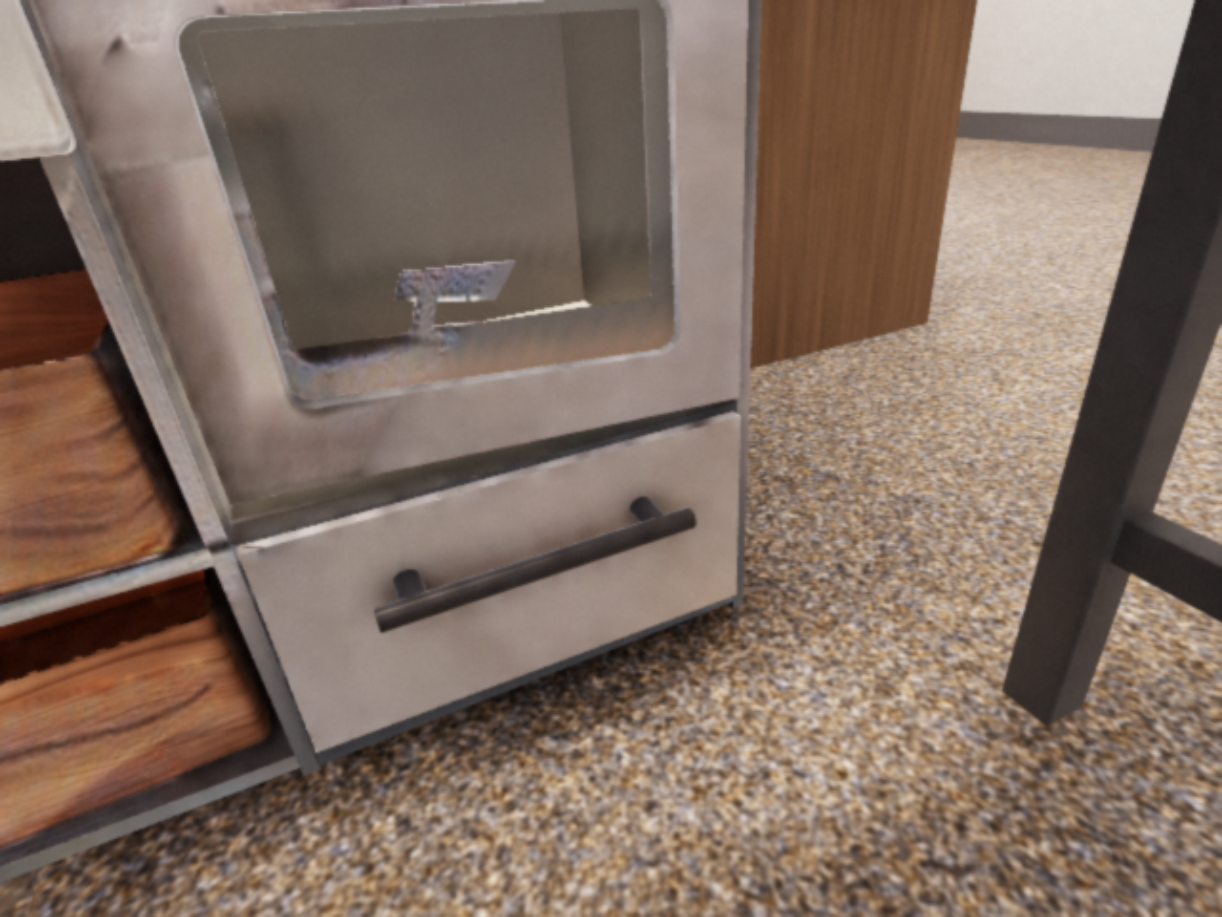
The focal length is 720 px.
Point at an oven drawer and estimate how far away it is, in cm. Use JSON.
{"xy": [430, 579], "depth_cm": 43.4}
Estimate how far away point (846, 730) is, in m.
0.47
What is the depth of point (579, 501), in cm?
45.6
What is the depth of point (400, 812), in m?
0.44
